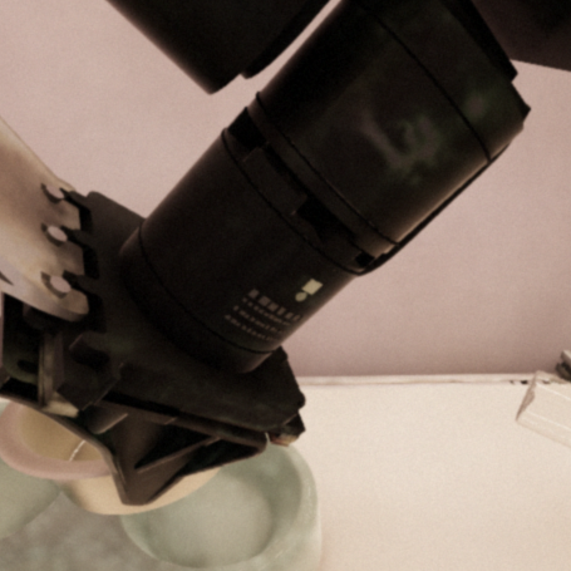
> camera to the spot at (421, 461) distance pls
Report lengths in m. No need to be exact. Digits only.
0.45
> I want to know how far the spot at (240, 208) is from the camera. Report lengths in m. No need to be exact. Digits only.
0.13
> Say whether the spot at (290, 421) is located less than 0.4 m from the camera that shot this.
yes
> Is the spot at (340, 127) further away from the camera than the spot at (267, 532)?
no
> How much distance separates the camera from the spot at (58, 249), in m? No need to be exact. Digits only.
0.14
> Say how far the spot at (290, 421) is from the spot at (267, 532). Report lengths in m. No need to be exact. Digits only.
0.22
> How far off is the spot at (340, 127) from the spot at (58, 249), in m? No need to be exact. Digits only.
0.08
